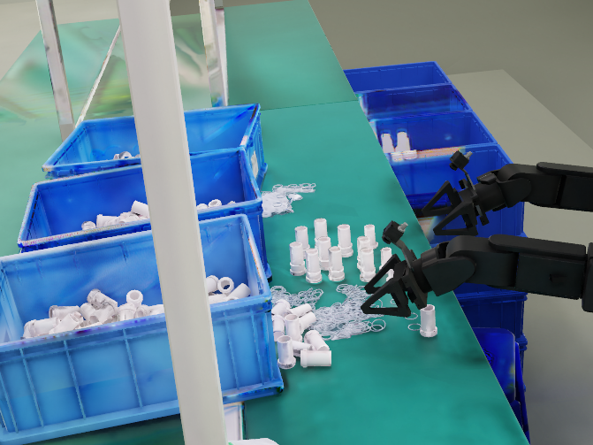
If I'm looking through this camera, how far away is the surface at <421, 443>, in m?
about 1.42 metres

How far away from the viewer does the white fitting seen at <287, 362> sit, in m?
about 1.64 metres

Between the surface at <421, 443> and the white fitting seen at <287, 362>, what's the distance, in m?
about 0.30 metres

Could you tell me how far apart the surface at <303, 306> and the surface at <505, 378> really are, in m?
about 0.60 metres

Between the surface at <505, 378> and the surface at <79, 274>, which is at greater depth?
the surface at <505, 378>

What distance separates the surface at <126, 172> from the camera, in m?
about 2.15 metres

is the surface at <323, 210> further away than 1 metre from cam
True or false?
true

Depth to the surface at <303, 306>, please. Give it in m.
about 1.79 metres

